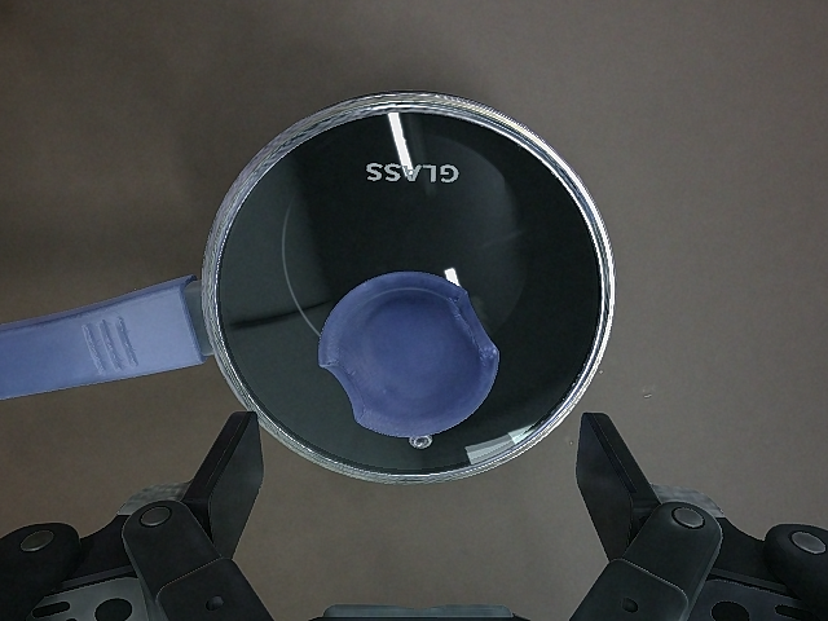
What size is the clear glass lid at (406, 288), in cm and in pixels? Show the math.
Real size ≈ 16.9 cm
Opposite edges: (201, 288), (617, 288)
Size in the image = 617 - 201 = 416 px
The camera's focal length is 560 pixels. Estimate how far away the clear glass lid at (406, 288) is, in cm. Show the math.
Depth = focal length · real size / size in the image = 560 · 16.9 / 416 = 22.8 cm
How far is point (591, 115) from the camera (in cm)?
28.9
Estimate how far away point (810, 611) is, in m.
0.093
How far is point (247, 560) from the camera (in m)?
0.389
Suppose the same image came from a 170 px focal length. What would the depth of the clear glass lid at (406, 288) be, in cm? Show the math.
Depth = focal length · real size / size in the image = 170 · 16.9 / 416 = 6.9 cm
